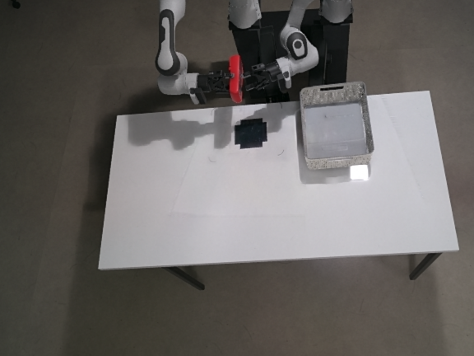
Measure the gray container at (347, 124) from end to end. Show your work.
Physical size: about 38.5 cm
Opposite edges: (332, 84), (341, 167)
Size in the image = sqrt((341 - 332)^2 + (167 - 84)^2) = 83 px
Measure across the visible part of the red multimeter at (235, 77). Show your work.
Physical size: about 20.1 cm
Opposite edges: (235, 55), (235, 101)
Size in the image = 101 - 55 = 46 px
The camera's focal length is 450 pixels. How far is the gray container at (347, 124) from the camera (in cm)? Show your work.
Depth = focal length * physical size / size in the image = 450 * 38.5 / 83 = 208.7 cm
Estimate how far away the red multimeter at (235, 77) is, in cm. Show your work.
Depth = focal length * physical size / size in the image = 450 * 20.1 / 46 = 196.6 cm
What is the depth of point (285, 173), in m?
2.036
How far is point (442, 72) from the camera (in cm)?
303.2
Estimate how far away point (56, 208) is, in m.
2.930
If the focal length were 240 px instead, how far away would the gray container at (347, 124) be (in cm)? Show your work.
Depth = focal length * physical size / size in the image = 240 * 38.5 / 83 = 111.3 cm
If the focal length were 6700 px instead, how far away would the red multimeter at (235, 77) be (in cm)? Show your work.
Depth = focal length * physical size / size in the image = 6700 * 20.1 / 46 = 2927.6 cm
